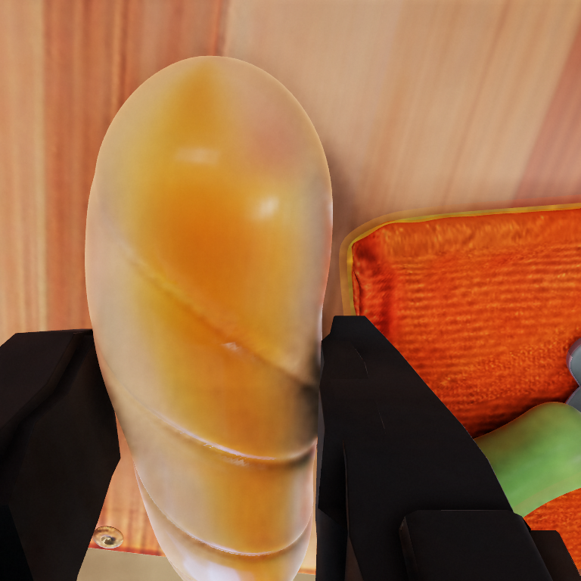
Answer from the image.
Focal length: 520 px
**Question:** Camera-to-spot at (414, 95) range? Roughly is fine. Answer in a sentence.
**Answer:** Along the camera's viewing axis, the spot at (414, 95) is 9 cm out.

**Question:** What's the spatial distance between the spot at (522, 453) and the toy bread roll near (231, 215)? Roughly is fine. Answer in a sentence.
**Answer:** The estimated distance from the toy bread roll near (231, 215) to the spot at (522, 453) is 8 cm.

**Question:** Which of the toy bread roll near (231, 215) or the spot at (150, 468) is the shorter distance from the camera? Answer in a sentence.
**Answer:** Between the toy bread roll near (231, 215) and the spot at (150, 468), the one more in the foreground is the toy bread roll near (231, 215).

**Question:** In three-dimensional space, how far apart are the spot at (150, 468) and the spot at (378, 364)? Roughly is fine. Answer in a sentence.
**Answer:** A straight line from the spot at (150, 468) to the spot at (378, 364) would be 4 cm long.

